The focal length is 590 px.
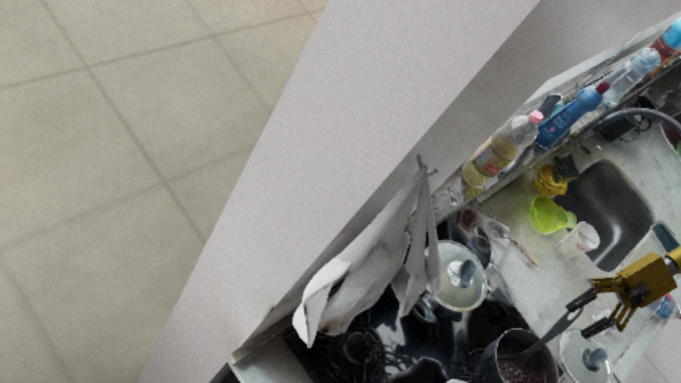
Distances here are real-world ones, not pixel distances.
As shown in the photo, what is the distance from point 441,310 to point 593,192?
112.8 cm

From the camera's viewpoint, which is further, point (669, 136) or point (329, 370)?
point (669, 136)

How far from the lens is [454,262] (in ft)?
4.299

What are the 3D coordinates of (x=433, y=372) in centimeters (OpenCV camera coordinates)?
(21.0, 41.0, 133.4)

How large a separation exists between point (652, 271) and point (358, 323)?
65.5 cm

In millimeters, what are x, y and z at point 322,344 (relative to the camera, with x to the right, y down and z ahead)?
(-38, 323, 1244)

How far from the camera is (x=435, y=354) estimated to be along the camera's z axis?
136.2cm

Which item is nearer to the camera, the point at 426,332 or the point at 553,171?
the point at 426,332

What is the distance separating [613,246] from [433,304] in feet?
3.598

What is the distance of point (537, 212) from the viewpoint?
175.7 cm

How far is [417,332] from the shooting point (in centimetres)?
137.1

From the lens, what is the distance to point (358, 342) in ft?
4.053

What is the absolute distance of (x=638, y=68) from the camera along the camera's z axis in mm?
1835

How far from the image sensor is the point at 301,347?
123.9 cm

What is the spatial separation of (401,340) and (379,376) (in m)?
0.104

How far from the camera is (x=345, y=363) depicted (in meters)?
1.252

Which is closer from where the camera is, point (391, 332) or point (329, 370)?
point (329, 370)

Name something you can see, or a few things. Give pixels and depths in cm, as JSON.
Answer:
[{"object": "green plastic container", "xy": [541, 207], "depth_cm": 177.2}, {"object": "glass pan lid", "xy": [593, 366], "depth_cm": 149.4}, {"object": "grey bean pot", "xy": [501, 376], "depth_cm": 123.8}]
